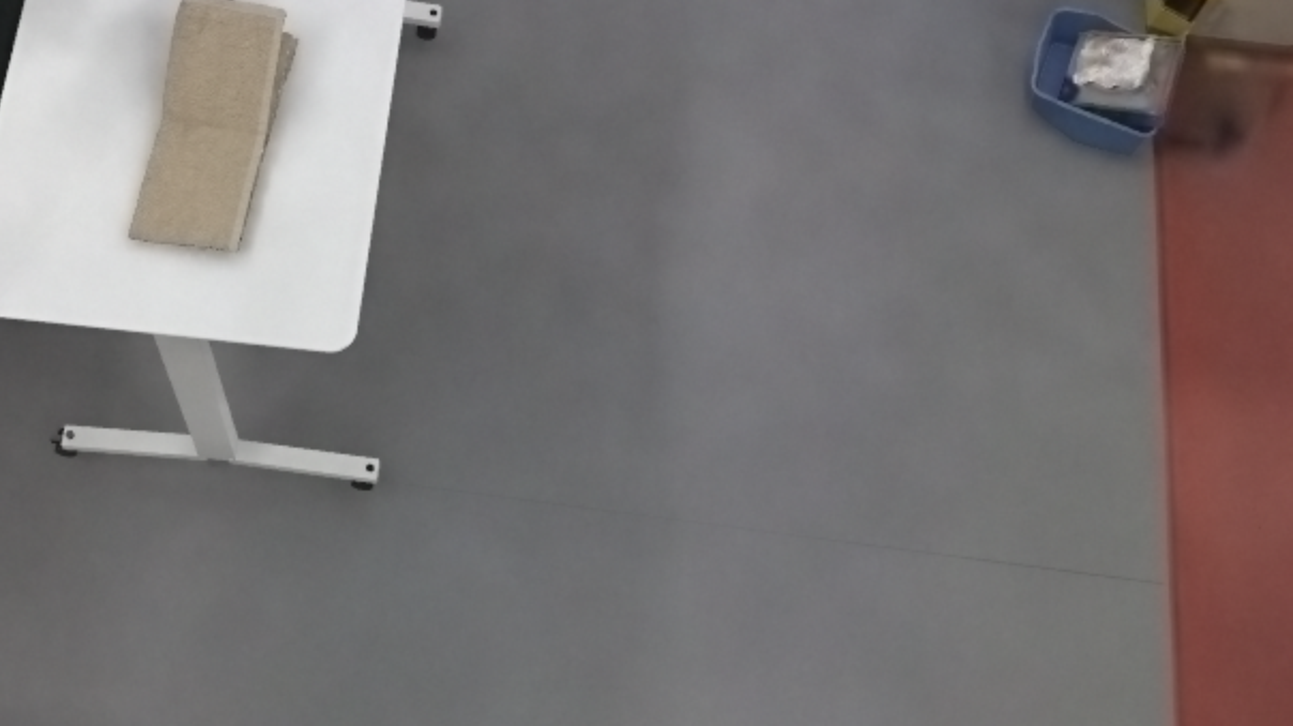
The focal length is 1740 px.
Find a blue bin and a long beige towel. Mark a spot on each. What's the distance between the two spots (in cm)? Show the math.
Blue bin: at (1107, 86), depth ≈ 356.5 cm
Long beige towel: at (195, 178), depth ≈ 262.4 cm
Offset in the image plane ≈ 175.1 cm
Depth offset = 356.5 - 262.4 = 94.1 cm
Straight-line distance = √(offset in the image plane² + depth offset²) = √(175.1² + 94.1²) = 198.8 cm
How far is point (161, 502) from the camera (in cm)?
329.5
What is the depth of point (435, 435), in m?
3.357
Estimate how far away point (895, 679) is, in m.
3.204
